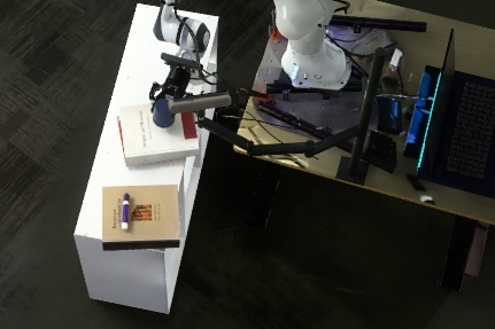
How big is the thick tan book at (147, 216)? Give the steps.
Physical span ≈ 24.3 cm
Edges: (102, 218), (179, 216)
Span in pixels = sqrt((179 - 102)^2 + (218 - 216)^2) = 77 px
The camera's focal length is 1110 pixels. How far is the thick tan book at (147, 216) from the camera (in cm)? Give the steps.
Distance from the camera = focal length * physical span / span in pixels = 1110 * 24.3 / 77 = 350.3 cm
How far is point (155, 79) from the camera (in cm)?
381.4
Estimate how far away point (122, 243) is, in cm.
347.1
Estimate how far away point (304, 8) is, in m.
3.258
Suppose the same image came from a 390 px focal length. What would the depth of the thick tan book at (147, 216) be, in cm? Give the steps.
Distance from the camera = focal length * physical span / span in pixels = 390 * 24.3 / 77 = 123.1 cm
